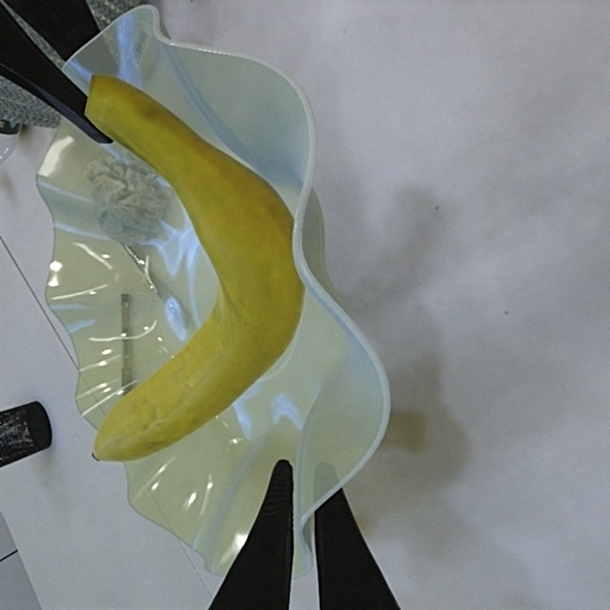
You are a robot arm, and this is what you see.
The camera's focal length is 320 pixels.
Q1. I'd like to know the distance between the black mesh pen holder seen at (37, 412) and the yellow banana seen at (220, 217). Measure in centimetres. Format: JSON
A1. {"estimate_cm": 59.3}

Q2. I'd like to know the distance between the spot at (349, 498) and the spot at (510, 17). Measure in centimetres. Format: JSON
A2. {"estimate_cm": 28.8}

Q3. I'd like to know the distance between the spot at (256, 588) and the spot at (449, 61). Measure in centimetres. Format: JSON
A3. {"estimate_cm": 22.2}

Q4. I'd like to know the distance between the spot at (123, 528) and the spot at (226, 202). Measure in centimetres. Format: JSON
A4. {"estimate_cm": 50.0}

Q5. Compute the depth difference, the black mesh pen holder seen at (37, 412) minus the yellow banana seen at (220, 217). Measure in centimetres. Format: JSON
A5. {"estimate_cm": 40.2}

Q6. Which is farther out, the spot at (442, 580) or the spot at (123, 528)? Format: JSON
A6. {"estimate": "spot at (123, 528)"}

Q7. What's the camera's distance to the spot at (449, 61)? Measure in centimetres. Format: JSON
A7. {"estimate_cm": 16.2}

